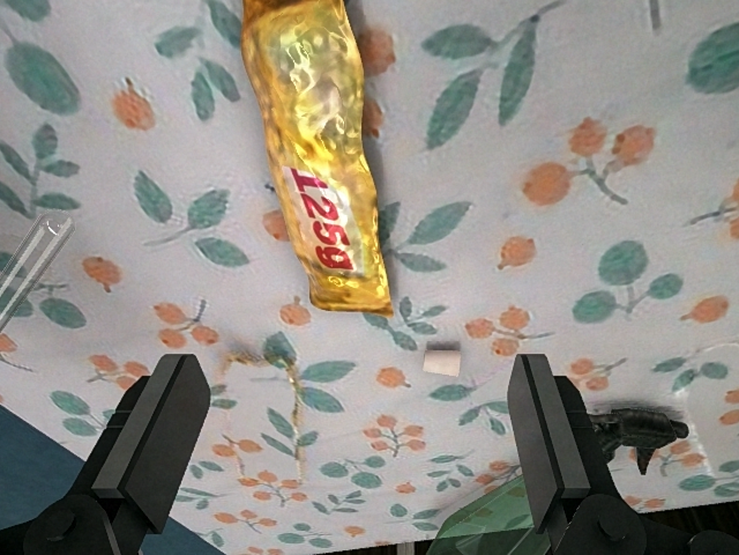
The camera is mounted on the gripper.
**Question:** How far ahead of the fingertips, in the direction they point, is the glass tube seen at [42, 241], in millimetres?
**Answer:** approximately 139mm

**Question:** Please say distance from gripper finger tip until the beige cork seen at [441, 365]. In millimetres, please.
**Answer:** approximately 217mm

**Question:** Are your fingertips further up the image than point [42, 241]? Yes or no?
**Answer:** no

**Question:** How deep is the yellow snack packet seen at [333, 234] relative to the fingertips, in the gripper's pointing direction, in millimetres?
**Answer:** approximately 124mm

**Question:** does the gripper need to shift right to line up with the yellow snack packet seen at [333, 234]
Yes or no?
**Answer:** no

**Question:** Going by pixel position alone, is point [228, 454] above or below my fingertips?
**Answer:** below

